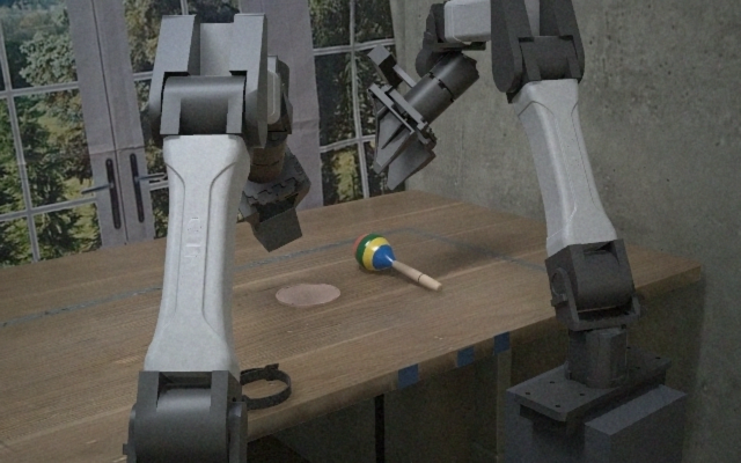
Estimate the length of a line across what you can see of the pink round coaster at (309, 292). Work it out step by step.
True span ≈ 9.5 cm
Opposite edges: (275, 295), (340, 295)
Apparent span = 340 - 275 = 65 px
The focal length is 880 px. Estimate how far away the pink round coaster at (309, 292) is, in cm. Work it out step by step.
Depth = focal length × true span / apparent span = 880 × 9.5 / 65 = 128.6 cm
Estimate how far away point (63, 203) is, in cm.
149.7
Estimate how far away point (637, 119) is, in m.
1.474
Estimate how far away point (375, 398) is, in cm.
210.8
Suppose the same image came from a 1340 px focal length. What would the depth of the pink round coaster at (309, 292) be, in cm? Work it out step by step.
Depth = focal length × true span / apparent span = 1340 × 9.5 / 65 = 195.8 cm
